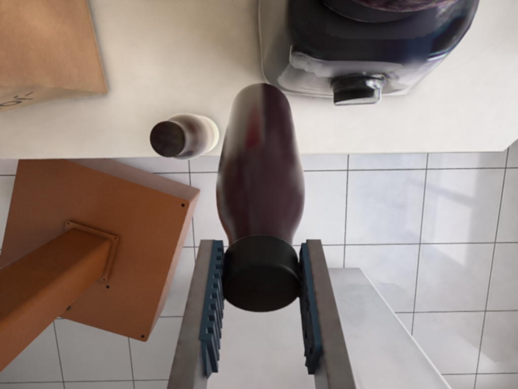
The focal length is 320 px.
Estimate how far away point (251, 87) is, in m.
0.241
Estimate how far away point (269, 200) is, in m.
0.142
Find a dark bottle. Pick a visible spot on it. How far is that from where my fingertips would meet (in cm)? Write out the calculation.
Where the fingertips would meet: pixel (260, 259), depth ≈ 13.5 cm
Dark bottle: pixel (260, 155), depth ≈ 15.9 cm
Forward = object depth - fingertip depth = 15.9 - 13.5 = 2.4 cm
Right of the fingertips ≈ 0.0 cm
Down from the fingertips ≈ -4.6 cm
Straight-line distance = √(forward² + right² + down²) = √(2.4² + 0.0² + (-4.6)²) = 5.2 cm
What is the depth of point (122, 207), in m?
1.065
